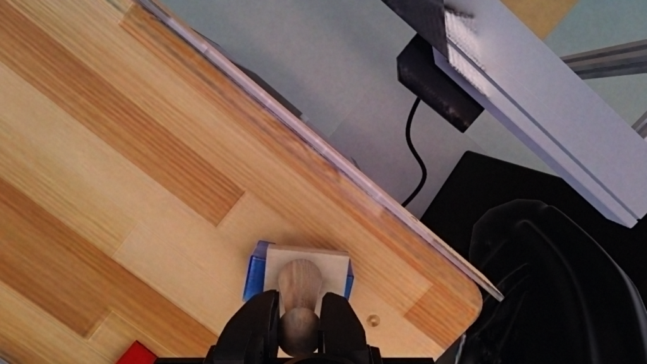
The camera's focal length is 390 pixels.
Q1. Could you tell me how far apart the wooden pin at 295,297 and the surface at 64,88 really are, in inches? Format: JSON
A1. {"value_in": 7.3}

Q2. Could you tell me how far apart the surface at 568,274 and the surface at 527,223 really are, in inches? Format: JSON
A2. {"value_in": 3.7}

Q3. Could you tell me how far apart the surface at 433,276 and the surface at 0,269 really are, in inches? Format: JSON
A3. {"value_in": 11.1}

